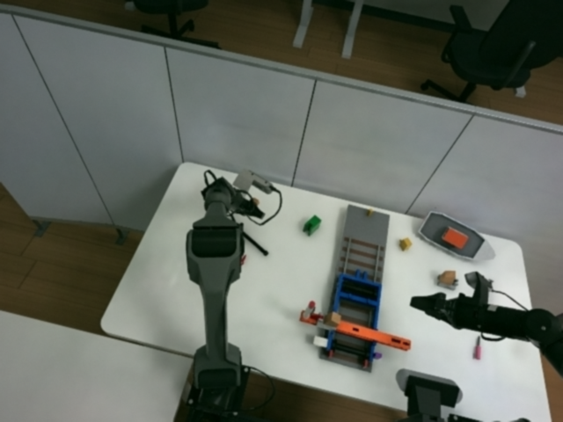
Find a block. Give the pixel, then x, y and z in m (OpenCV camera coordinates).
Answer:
[443,282], at (0.481, 0.213, 1.125)

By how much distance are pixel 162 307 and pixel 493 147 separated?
3.218 ft

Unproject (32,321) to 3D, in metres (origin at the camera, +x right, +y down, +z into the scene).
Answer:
(-0.635, 0.281, 0.965)

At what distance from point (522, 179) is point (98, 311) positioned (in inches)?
68.39

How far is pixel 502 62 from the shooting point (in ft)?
7.120

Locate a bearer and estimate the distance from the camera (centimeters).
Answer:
(309, 313), 92.6 centimeters

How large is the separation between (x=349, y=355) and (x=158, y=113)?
2.919ft

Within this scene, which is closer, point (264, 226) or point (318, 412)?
point (264, 226)

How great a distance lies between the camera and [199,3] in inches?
94.69

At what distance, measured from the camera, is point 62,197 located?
1.649 m

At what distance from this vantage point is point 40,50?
41.34 inches

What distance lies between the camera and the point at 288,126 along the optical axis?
109.7 cm

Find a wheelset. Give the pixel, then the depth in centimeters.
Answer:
(339, 347), 96.7 centimeters

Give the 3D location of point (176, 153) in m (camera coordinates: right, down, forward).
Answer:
(-0.360, -0.197, 1.299)

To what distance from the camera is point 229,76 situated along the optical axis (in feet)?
3.283

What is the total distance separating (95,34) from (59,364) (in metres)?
0.829

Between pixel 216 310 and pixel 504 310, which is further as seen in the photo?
pixel 504 310

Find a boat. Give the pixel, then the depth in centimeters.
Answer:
[456,231], 115.3 centimeters

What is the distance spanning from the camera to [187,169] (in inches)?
50.65

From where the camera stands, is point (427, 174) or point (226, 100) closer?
point (226, 100)

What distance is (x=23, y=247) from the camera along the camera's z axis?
6.096ft
